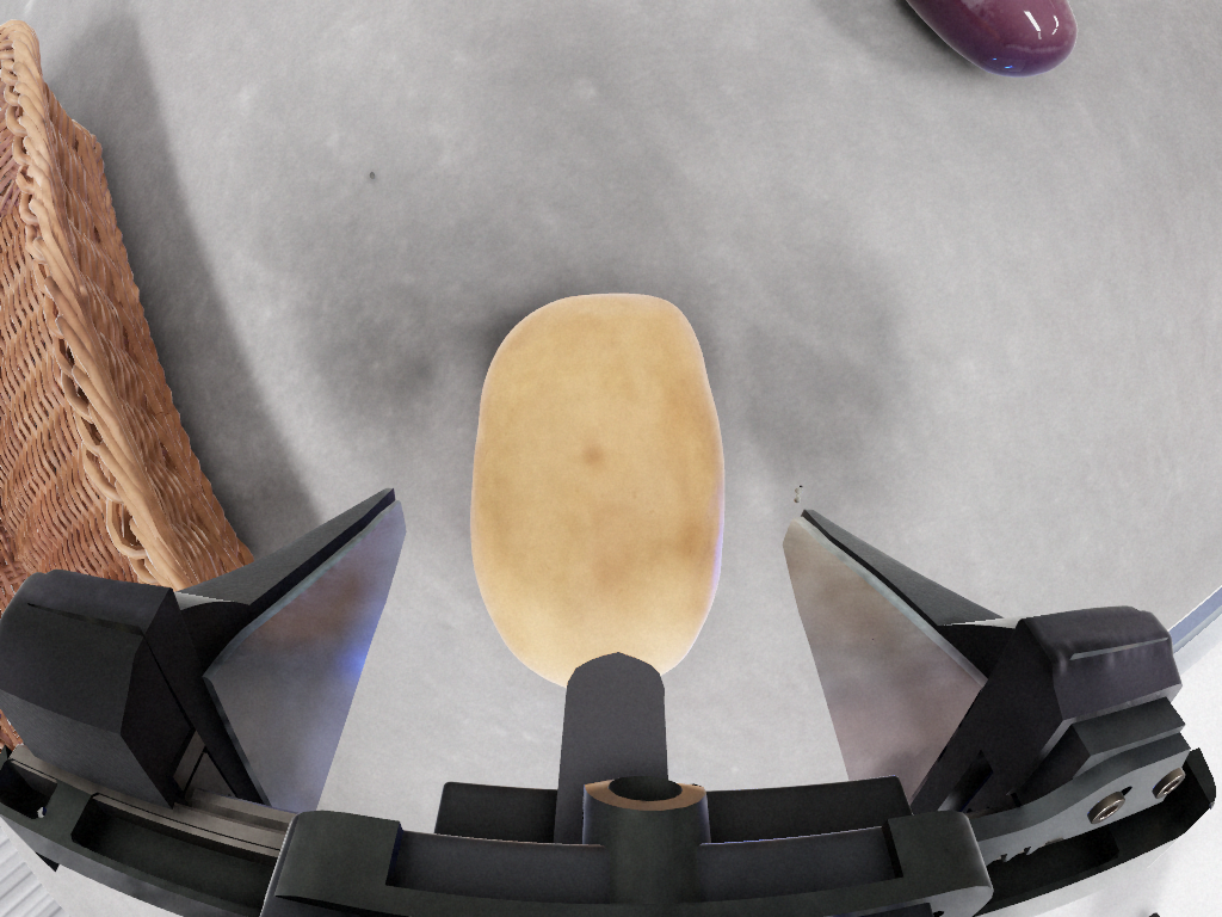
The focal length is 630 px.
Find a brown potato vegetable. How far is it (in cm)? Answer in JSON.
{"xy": [643, 511], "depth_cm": 11.5}
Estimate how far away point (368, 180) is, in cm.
16.6
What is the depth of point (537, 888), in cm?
3.6
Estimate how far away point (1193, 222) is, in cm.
13.8
